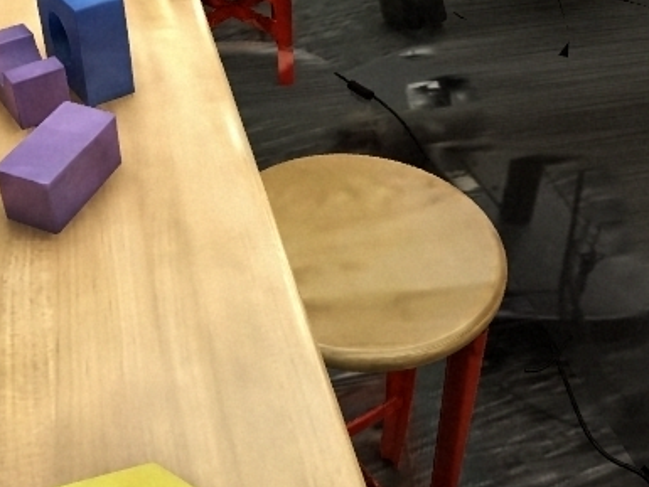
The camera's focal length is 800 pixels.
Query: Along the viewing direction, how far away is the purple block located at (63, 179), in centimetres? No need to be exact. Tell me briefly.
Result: That's 45 cm.
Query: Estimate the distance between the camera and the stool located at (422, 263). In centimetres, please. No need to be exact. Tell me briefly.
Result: I'd estimate 90 cm.
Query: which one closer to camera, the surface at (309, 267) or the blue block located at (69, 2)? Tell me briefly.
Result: The blue block located at (69, 2), I think.
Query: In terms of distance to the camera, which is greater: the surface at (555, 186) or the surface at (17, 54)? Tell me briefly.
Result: The surface at (555, 186) is more distant.
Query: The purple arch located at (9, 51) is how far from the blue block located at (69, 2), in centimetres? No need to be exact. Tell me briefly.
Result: Looks like 7 cm.
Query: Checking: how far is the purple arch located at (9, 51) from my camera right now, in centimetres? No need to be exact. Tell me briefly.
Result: 55 cm or so.
